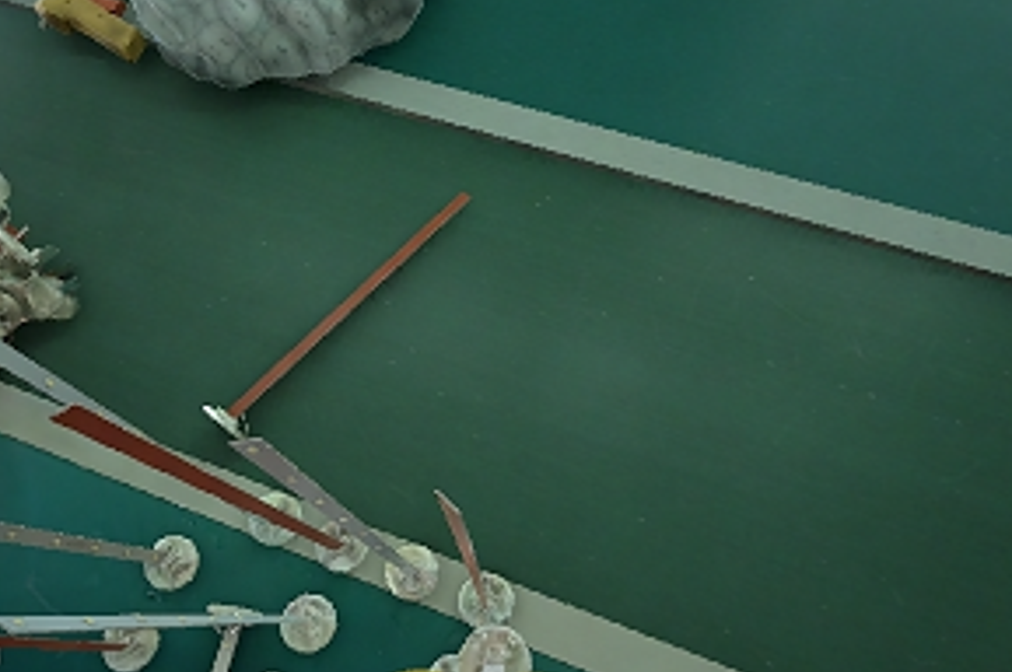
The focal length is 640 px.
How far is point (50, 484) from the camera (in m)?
0.516
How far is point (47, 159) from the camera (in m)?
0.637
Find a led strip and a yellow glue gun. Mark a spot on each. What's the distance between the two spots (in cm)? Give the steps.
Led strip: pixel (481, 656), depth ~ 35.5 cm
Yellow glue gun: pixel (96, 15), depth ~ 65.4 cm
Gap in the image plane ~ 66.7 cm
Depth gap = 65.4 - 35.5 = 29.9 cm
Total distance = sqrt(gap in the image plane**2 + depth gap**2) = sqrt(66.7**2 + 29.9**2) = 73.1 cm
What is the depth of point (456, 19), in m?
0.661
